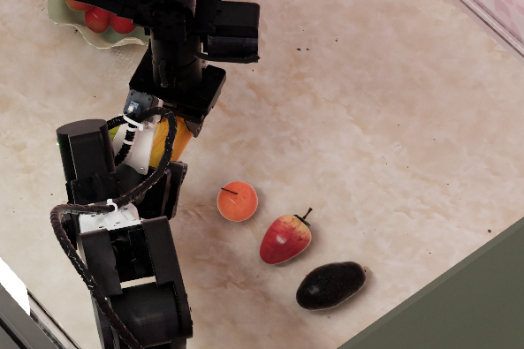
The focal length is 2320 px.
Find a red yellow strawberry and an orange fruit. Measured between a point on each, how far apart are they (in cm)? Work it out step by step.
Red yellow strawberry: pixel (272, 249), depth ≈ 281.7 cm
Orange fruit: pixel (229, 202), depth ≈ 284.7 cm
Difference across the image ≈ 7.8 cm
Depth difference = 284.7 - 281.7 = 3.0 cm
Distance = √(difference across the image² + depth difference²) = √(7.8² + 3.0²) = 8.4 cm
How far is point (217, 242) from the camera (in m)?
2.857
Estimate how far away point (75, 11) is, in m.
3.015
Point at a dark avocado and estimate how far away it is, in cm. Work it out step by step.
Position in the image: (316, 290)
Edges: (298, 305), (360, 264)
Size in the image = √((360 - 298)² + (305 - 264)²) = 74 px
Actual size ≈ 9.1 cm
Depth = focal length × actual size / size in the image = 2320 × 9.1 / 74 = 285.3 cm
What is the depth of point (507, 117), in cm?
297.2
